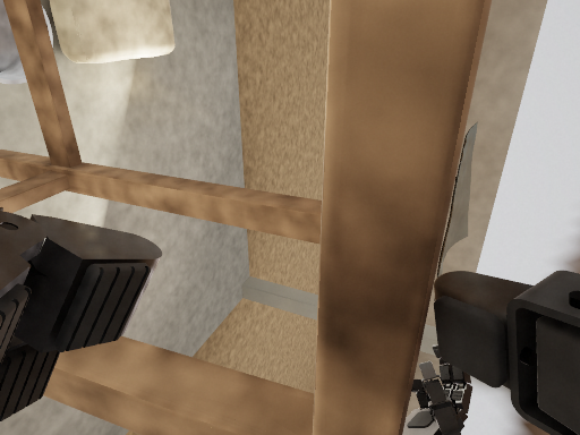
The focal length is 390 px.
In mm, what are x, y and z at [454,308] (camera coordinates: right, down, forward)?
(41, 22, 97)

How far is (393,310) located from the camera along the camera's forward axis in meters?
0.102

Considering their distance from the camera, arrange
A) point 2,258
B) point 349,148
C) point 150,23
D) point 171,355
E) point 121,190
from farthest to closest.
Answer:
point 150,23
point 121,190
point 171,355
point 349,148
point 2,258

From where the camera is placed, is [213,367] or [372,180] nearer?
[372,180]

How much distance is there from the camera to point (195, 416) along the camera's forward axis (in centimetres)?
19.0

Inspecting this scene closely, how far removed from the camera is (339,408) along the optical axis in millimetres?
127

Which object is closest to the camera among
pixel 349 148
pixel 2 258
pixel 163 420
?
pixel 2 258

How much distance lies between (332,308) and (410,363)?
26 millimetres

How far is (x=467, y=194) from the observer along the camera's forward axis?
7.24 inches

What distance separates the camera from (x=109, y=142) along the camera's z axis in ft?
5.836

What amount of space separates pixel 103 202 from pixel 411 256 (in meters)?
1.936

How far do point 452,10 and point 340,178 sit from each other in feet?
0.129

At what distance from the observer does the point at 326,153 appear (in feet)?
0.301

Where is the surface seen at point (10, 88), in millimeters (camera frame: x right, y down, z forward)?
(-961, -442, 1356)

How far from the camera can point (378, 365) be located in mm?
112

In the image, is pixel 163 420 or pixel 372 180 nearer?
pixel 372 180

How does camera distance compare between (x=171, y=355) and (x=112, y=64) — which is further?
(x=112, y=64)

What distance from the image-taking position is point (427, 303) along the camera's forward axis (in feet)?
0.326

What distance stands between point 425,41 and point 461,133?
0.019 meters

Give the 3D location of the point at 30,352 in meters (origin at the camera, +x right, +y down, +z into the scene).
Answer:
(-0.061, 0.032, 0.092)

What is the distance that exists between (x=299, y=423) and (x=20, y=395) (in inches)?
4.84

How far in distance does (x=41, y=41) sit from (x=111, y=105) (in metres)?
1.405

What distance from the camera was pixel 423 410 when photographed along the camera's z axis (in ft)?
2.452
